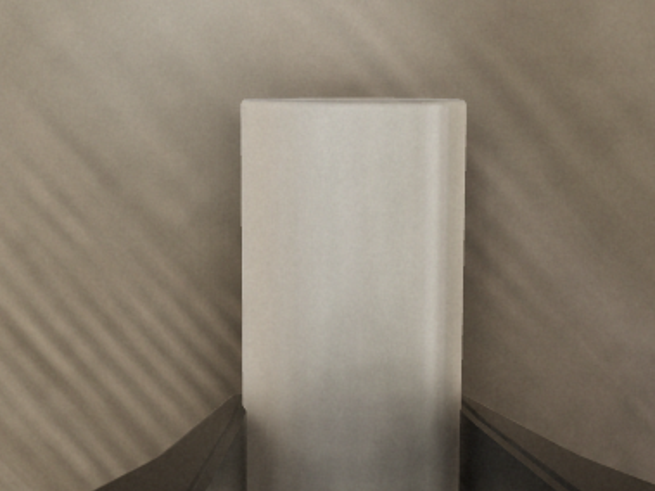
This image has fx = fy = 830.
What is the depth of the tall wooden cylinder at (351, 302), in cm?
10.5
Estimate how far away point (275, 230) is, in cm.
10.0
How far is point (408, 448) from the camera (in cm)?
9.9
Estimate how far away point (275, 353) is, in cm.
10.1
